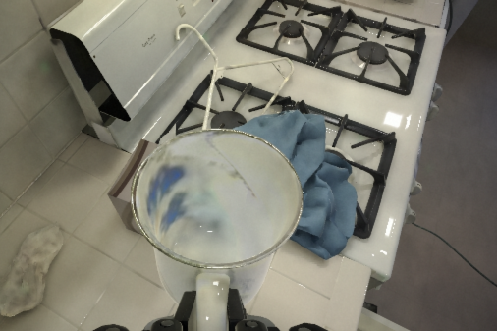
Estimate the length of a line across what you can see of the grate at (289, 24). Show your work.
Physical size ≈ 22.4 cm
Edges: (254, 13), (330, 37)
Apparent size = √((330 - 254)² + (37 - 13)²) = 80 px
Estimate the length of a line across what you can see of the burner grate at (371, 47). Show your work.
Physical size ≈ 22.9 cm
Edges: (331, 35), (419, 63)
Apparent size = √((419 - 331)² + (63 - 35)²) = 92 px
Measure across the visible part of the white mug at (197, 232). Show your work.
Physical size ≈ 10.7 cm
Edges: (166, 290), (252, 134)
Apparent size = √((252 - 166)² + (290 - 134)²) = 178 px
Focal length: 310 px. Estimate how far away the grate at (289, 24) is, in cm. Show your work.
Distance = focal length × physical size / apparent size = 310 × 22.4 / 80 = 86.8 cm
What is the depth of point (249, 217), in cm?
22.9
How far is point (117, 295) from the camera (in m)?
0.505
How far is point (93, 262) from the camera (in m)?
0.531
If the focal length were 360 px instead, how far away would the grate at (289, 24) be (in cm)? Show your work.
Distance = focal length × physical size / apparent size = 360 × 22.4 / 80 = 100.8 cm
